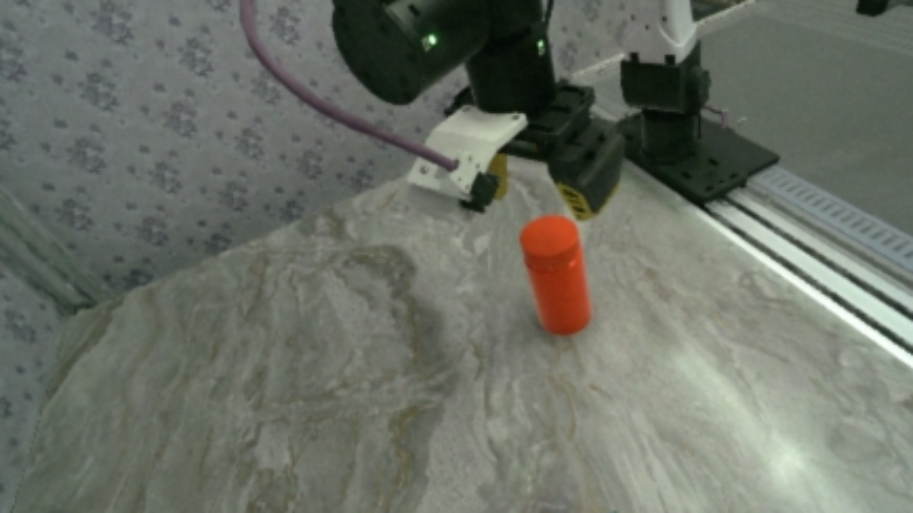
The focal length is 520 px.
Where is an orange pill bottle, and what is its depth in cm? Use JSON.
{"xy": [558, 297], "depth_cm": 45.1}
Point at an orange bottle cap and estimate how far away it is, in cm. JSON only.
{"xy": [556, 232], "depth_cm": 43.9}
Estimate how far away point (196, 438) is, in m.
0.48
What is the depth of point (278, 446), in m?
0.46
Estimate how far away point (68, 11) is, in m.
0.57
